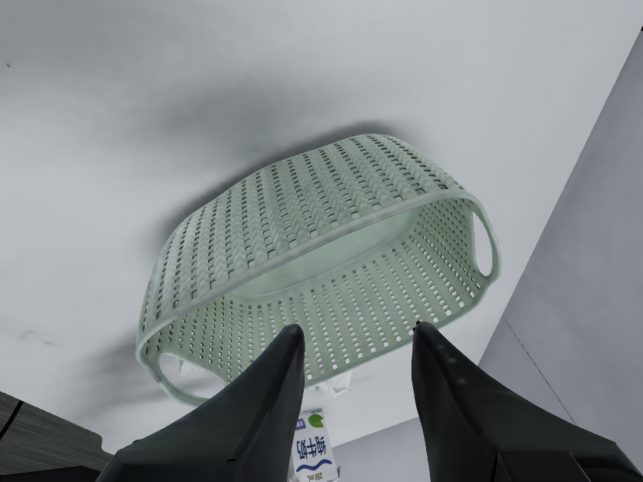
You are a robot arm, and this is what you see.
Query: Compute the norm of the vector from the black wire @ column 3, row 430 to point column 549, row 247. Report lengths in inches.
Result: about 29.9 inches
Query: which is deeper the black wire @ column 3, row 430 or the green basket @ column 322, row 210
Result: the black wire
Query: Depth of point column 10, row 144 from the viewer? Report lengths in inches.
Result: about 7.9 inches
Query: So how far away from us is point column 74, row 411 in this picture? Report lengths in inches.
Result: about 16.2 inches
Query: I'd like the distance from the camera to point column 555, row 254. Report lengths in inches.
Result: about 15.3 inches
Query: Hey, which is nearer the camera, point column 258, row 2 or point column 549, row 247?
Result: point column 258, row 2
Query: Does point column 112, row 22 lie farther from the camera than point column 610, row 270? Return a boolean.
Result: false
